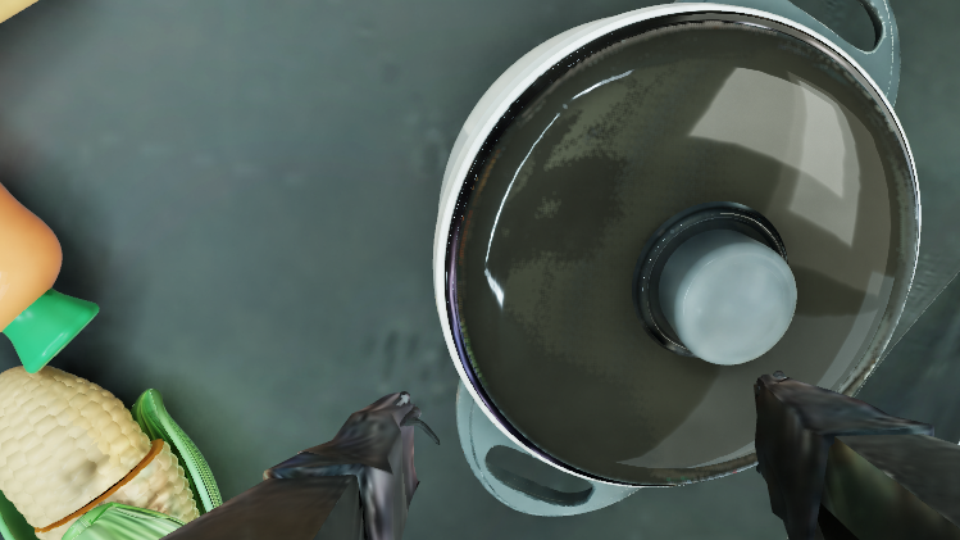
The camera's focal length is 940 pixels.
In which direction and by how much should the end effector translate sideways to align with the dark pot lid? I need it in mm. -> That's 19 mm to the right.
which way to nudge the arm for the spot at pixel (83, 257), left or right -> I'm going with left.
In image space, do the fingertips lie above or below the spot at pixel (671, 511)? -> In the image, the fingertips are above the spot at pixel (671, 511).
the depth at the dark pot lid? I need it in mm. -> The depth is 202 mm.
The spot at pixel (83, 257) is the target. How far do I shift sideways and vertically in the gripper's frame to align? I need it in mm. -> You'd move 124 mm to the left and 23 mm down.
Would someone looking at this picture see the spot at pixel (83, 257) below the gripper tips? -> No.
